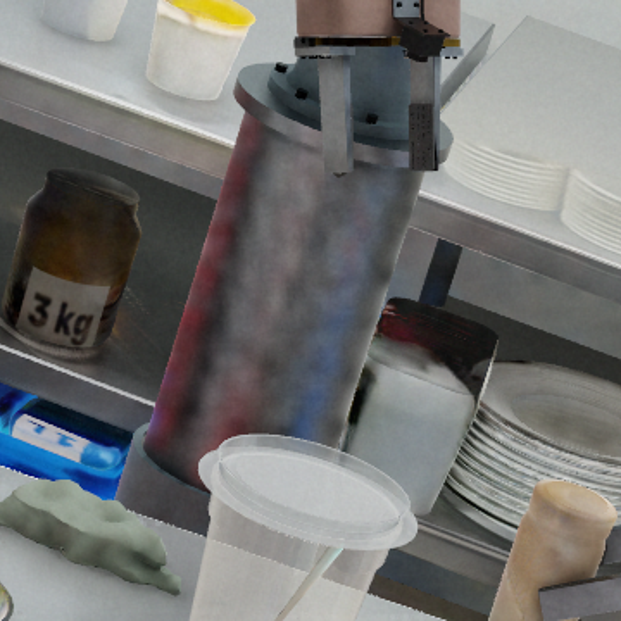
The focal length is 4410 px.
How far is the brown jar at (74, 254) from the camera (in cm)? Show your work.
Actual size ~ 18.6 cm
Edges: (51, 343), (96, 172)
Size in the image = sqrt((96 - 51)**2 + (343 - 172)**2) = 177 px
Depth = focal length * actual size / size in the image = 4410 * 18.6 / 177 = 463.4 cm
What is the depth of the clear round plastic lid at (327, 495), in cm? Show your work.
Actual size ~ 15.7 cm
Edges: (201, 458), (417, 523)
Size in the image = sqrt((417 - 201)**2 + (523 - 458)**2) = 226 px
Depth = focal length * actual size / size in the image = 4410 * 15.7 / 226 = 306.4 cm
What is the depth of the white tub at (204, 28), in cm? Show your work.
Actual size ~ 8.8 cm
Edges: (152, 39), (237, 54)
Size in the image = sqrt((237 - 152)**2 + (54 - 39)**2) = 86 px
Depth = focal length * actual size / size in the image = 4410 * 8.8 / 86 = 451.3 cm
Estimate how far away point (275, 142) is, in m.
3.569
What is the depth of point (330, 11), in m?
3.215
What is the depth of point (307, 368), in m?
3.619
